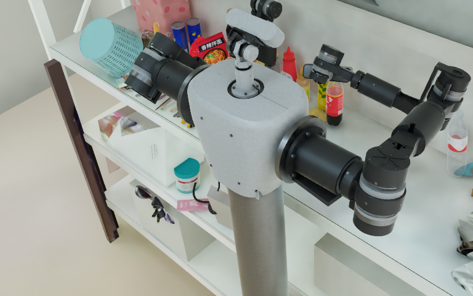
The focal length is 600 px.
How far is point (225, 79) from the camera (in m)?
1.507
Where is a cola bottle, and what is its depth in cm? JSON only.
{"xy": [332, 90], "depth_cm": 201.7}
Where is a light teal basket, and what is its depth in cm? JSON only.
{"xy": [109, 50], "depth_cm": 231.6}
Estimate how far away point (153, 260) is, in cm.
338.2
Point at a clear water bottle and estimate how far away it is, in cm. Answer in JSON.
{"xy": [457, 131], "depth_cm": 178.5}
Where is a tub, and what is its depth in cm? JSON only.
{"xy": [183, 170], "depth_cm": 259.1}
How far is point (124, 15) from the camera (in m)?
2.877
